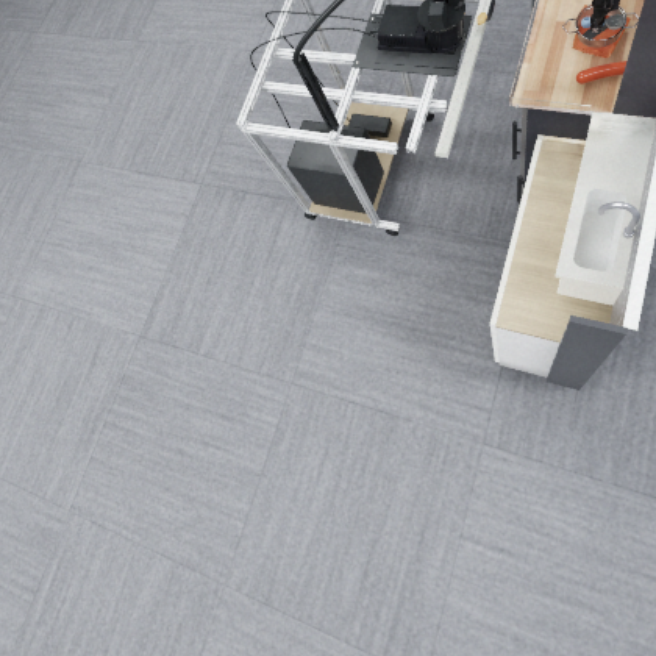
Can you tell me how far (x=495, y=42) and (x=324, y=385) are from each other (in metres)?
1.332

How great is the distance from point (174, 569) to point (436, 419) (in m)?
0.918

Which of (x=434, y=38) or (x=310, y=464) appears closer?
(x=434, y=38)

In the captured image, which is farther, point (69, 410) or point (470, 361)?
point (69, 410)

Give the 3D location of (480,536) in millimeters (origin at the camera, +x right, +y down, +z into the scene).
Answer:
(410, 551, 1579)

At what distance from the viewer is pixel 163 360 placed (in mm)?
1997

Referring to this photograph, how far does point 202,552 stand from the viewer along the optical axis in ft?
5.902

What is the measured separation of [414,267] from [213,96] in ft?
3.708

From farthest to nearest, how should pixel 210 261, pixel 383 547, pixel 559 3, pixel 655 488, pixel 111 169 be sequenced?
pixel 111 169 > pixel 210 261 > pixel 383 547 > pixel 655 488 > pixel 559 3

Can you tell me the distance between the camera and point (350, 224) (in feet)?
6.256

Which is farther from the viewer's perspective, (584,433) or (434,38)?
(584,433)

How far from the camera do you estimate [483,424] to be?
1639 mm

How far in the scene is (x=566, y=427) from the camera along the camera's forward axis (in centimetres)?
157.3

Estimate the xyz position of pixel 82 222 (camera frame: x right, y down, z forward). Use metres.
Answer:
(-0.983, -0.431, 2.257)

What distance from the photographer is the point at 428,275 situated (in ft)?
5.855

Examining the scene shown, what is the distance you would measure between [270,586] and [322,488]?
0.306 meters

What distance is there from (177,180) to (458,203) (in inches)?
42.76

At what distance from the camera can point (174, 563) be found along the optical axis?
1.817 m

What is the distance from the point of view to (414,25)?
4.066 feet

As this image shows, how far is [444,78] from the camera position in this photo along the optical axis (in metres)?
1.931

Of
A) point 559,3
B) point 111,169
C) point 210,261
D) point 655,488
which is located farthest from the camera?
point 111,169

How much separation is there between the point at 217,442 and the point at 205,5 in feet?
6.050

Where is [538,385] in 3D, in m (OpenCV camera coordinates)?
(0.595, 0.154, 1.618)
